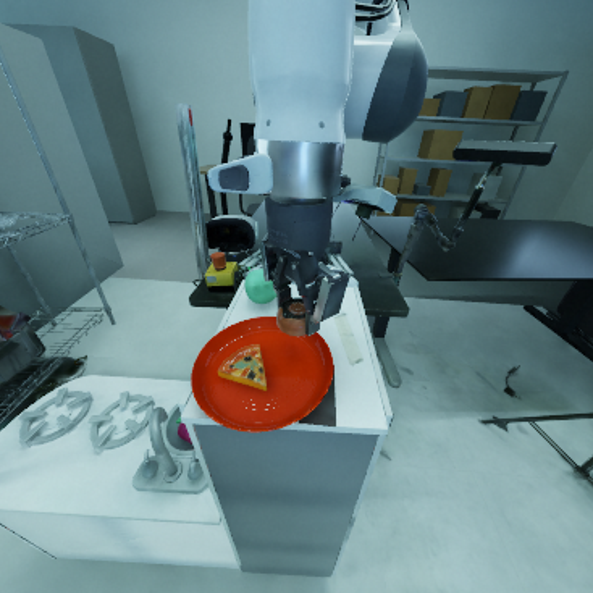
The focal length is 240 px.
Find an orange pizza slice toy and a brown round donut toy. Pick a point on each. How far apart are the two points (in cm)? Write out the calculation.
Orange pizza slice toy: at (251, 372), depth ≈ 30.8 cm
Brown round donut toy: at (290, 309), depth ≈ 33.2 cm
Difference in the image plane ≈ 9.0 cm
Depth difference = 33.2 - 30.8 = 2.4 cm
Straight-line distance = √(difference in the image plane² + depth difference²) = √(9.0² + 2.4²) = 9.3 cm
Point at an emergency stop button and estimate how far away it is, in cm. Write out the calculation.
Pixel: (228, 272)
Opposite edges: (222, 252), (222, 292)
Apparent size = 292 - 252 = 40 px
Physical size ≈ 11.4 cm
Depth = focal length · physical size / apparent size = 240 · 11.4 / 40 = 68.4 cm
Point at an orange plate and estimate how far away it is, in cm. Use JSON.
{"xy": [228, 399], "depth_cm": 29.2}
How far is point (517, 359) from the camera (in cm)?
145.0
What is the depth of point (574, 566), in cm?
73.6
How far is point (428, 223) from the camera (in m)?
0.67
